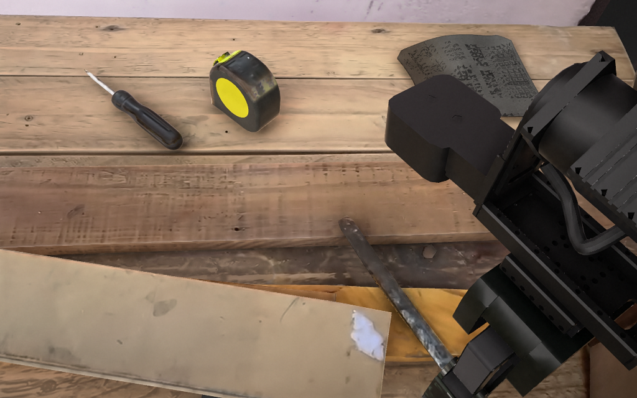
Q: i need the depth for the point at x=561, y=124
(Unit: inches) Spell it out.
A: Nine inches.
Q: What's the range from the camera to the black handled screwdriver at x=135, y=111 in inches? Spell it out.
A: Twenty-two inches.
Q: closer one? the point at x=290, y=165 / the point at x=448, y=101
A: The point at x=448, y=101.
Q: what's the real distance the dark steel file at x=374, y=265 to the black handled screwdriver at x=135, y=111
(Unit: inches) Spell it out.
A: Eleven inches.
Q: camera to the dark steel file at x=374, y=265 distance pls
(Unit: inches) Spell it out.
A: Nineteen inches.
Q: Can you tell how far the point at x=461, y=50 is from the camera in inches? Spell it out.
A: Twenty-six inches.
